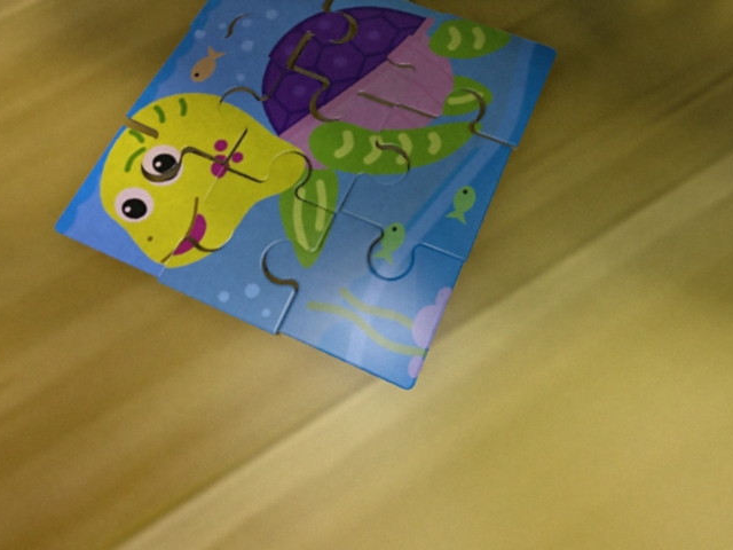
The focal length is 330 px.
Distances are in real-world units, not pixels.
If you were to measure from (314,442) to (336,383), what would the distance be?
1.2 centimetres

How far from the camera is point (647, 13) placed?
82mm

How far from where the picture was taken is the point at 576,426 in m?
0.063

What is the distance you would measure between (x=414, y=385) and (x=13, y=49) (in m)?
0.138

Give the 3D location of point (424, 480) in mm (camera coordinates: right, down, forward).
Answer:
(11, 40, 64)

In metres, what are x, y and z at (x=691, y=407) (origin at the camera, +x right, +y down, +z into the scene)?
(0.065, 0.026, 0.061)

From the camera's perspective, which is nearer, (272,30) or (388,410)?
(388,410)

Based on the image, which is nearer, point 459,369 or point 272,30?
point 459,369

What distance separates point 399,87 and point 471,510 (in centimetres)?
9.3

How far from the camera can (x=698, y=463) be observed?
0.059 m

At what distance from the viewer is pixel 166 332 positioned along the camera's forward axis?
0.076 meters

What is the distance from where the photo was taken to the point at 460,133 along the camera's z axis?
7.6 centimetres

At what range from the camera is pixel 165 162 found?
82 millimetres

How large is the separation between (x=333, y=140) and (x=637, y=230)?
7.2cm

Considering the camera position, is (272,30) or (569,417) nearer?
(569,417)

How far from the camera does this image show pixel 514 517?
61 millimetres

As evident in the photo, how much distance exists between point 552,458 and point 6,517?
0.353 ft

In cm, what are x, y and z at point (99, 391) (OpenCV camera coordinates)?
(-5.6, 2.5, 7.4)

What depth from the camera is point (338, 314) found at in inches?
2.75

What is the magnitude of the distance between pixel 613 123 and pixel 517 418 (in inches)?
2.87

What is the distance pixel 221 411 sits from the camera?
71 millimetres
